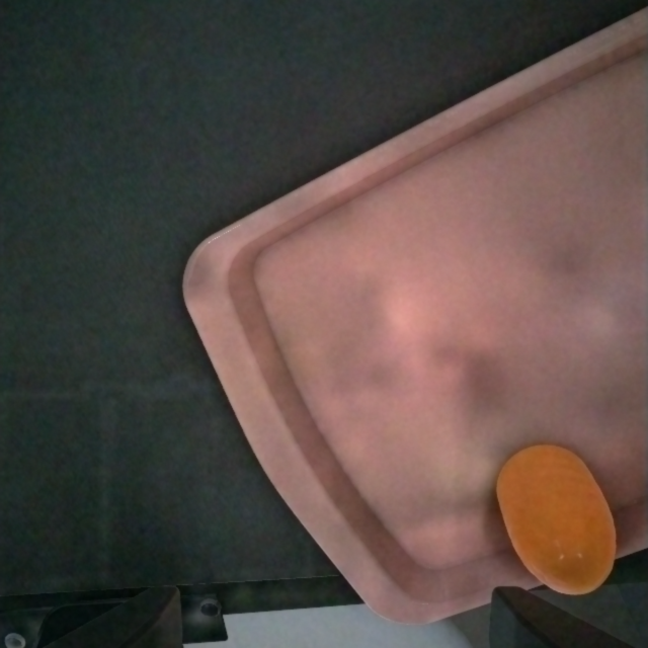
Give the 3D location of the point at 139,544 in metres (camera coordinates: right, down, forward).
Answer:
(-0.065, 0.077, 0.266)

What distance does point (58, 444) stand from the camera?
254mm

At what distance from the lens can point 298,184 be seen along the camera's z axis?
218mm

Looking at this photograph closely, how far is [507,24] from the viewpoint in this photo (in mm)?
200

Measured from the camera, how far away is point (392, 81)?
0.678ft

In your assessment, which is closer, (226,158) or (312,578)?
(226,158)

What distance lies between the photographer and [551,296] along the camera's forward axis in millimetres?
222

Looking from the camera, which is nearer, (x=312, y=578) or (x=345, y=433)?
(x=345, y=433)

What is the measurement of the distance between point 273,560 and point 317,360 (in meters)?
0.079

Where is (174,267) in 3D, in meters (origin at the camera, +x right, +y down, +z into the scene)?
(-0.045, -0.017, 0.229)

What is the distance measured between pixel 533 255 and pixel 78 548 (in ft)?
0.605

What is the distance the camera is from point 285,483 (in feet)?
0.778

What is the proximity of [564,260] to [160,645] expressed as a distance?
16.1 cm

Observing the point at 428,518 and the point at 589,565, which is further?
the point at 428,518

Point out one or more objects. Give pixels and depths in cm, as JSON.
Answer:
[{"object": "small orange fruit", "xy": [567, 517], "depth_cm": 21.7}]

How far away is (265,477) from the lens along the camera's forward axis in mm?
253

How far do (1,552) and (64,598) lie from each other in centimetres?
2.9

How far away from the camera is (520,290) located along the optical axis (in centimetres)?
22.2
